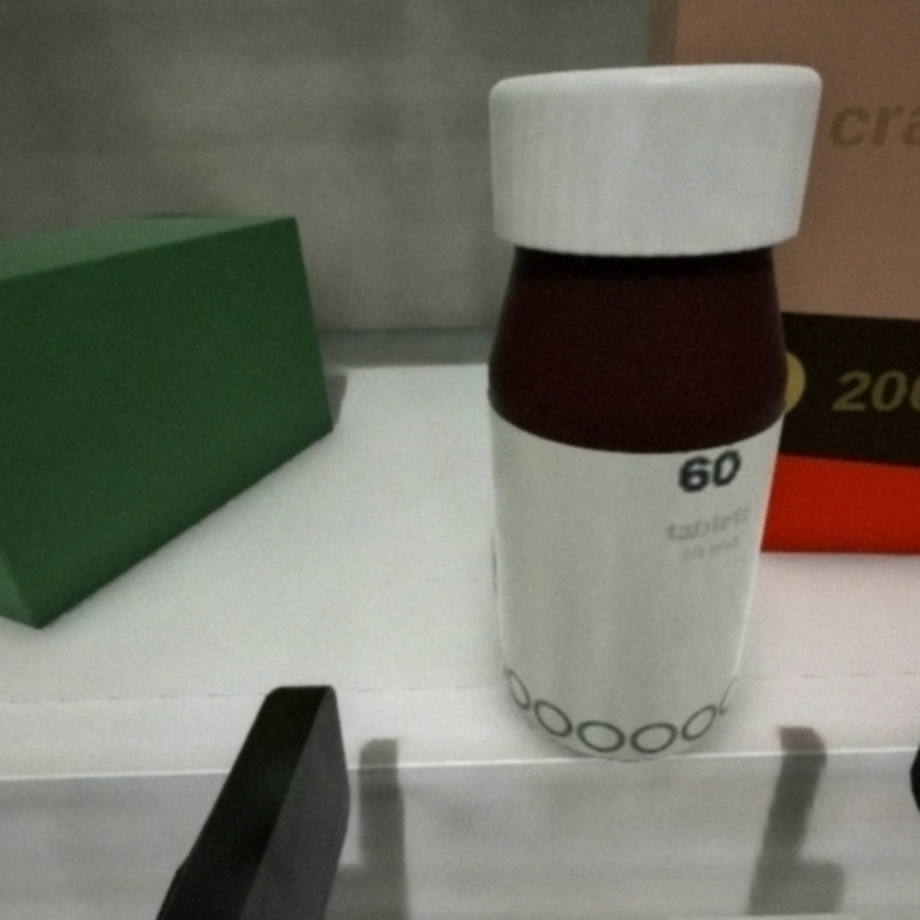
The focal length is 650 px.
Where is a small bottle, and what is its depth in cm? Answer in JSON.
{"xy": [607, 483], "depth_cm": 9.3}
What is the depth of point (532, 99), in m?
0.079
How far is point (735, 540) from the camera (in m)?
0.102
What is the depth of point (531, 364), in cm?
9.4
